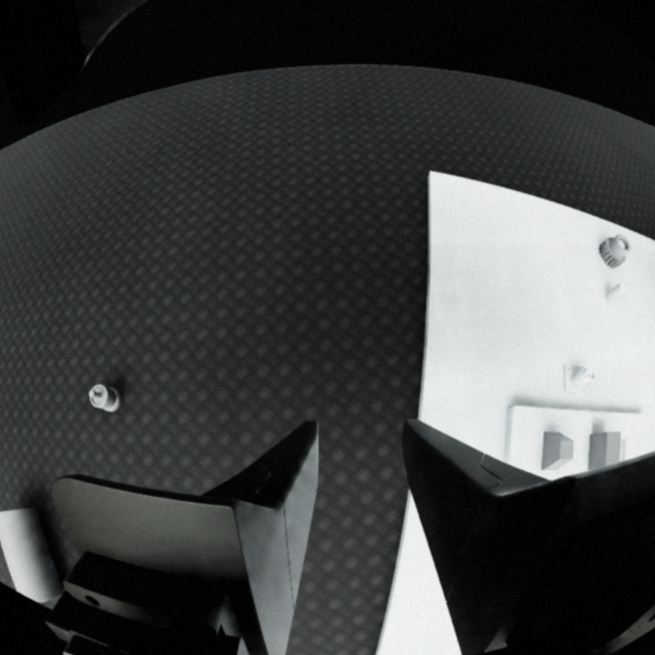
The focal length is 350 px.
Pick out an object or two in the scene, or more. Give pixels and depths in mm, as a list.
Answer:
- small stepped cylinder (112, 398): 173 mm
- grey block (551, 458): 147 mm
- thick light grey cylinder (18, 542): 120 mm
- small grey gear (610, 250): 198 mm

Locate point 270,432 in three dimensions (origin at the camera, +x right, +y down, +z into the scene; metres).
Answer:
(-0.030, 0.055, 0.177)

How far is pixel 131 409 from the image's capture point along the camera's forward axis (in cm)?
17.9

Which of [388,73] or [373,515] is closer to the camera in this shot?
[373,515]

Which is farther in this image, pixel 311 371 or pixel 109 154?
pixel 109 154

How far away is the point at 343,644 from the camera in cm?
13.6

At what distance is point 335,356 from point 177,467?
0.11 m

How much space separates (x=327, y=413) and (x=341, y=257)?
0.09 m

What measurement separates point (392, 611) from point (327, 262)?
0.662ft

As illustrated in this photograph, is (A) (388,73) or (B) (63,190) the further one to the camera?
(A) (388,73)

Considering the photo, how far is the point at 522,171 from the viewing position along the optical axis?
0.24 m

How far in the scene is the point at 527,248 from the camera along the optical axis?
0.21m

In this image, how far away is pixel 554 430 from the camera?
0.527 ft

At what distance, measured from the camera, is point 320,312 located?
7.84 inches

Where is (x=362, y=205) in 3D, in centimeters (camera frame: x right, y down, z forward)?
(2.3, -8.2, 22.5)

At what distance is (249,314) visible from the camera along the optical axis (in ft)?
0.65

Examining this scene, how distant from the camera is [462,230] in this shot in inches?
8.31

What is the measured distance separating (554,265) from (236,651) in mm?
256
